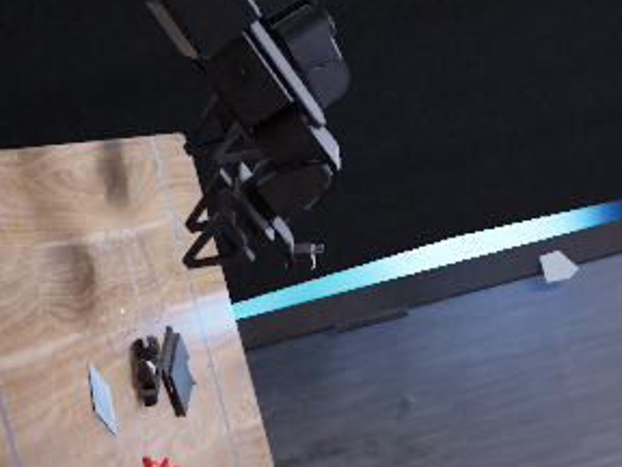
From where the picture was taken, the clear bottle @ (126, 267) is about 4.50 metres away.
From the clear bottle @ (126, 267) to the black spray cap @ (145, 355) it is 0.13 metres.
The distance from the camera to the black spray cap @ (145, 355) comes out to 4.57 metres.
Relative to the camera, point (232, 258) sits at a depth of 4.43 metres.
